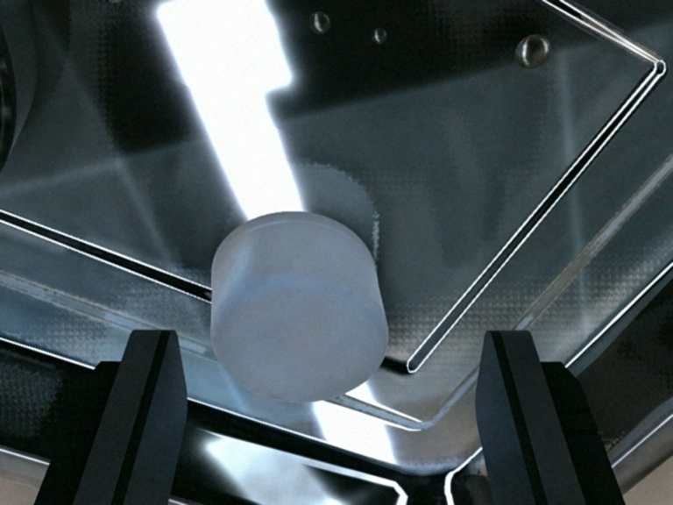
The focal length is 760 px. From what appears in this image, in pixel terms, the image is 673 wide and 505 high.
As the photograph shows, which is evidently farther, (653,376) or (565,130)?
(653,376)

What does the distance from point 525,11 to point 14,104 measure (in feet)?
0.254

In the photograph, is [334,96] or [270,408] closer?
[334,96]

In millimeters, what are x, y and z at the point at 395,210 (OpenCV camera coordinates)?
(11, -8, 138)

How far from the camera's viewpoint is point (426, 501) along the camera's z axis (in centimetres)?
18.5

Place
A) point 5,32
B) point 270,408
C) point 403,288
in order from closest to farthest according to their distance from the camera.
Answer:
point 5,32
point 403,288
point 270,408

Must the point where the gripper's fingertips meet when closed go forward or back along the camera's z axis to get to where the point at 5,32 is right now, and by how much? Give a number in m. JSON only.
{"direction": "back", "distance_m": 0.029}

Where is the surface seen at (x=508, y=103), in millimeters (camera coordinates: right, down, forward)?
(29, -25, 126)

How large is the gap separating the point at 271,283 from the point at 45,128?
4.6cm

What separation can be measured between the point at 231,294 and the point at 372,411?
59mm

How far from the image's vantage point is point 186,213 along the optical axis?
5.44 inches

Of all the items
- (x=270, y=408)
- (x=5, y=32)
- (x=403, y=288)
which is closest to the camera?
(x=5, y=32)

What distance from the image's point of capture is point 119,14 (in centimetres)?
11.6

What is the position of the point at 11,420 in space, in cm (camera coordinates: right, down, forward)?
(-6.7, 3.4, 15.6)

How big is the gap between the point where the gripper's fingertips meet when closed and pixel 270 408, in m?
0.043

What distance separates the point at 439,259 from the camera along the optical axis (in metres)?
0.145

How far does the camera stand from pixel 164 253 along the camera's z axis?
144 millimetres

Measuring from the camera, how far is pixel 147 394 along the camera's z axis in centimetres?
11.5

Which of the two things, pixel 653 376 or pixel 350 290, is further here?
pixel 653 376

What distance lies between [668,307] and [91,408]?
10.9cm

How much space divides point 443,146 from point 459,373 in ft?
0.182

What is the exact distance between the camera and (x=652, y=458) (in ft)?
0.521

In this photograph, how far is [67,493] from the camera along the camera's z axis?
0.105m

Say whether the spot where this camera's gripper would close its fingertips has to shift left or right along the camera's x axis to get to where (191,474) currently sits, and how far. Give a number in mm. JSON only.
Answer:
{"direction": "left", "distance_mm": 31}

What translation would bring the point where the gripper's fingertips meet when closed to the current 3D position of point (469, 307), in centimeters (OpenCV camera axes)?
(2.8, -1.1, 2.0)

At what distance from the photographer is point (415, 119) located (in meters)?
0.127

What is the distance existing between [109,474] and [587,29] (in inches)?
3.81
